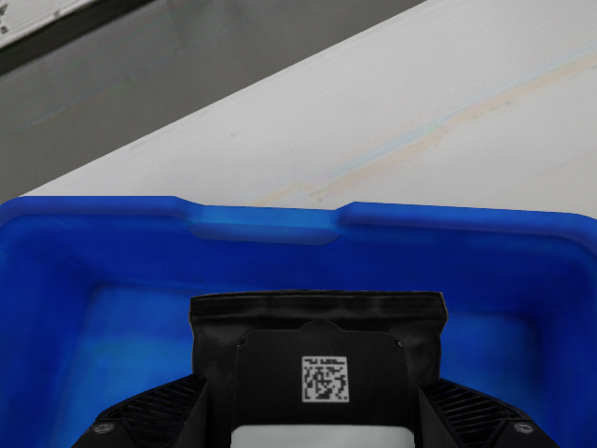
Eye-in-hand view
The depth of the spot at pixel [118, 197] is 10.9 inches.
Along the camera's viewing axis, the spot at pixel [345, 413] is 6.3 inches out.
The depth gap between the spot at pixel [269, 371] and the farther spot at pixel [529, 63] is 6.8 inches.
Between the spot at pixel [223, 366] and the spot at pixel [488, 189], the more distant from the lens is the spot at pixel [488, 189].
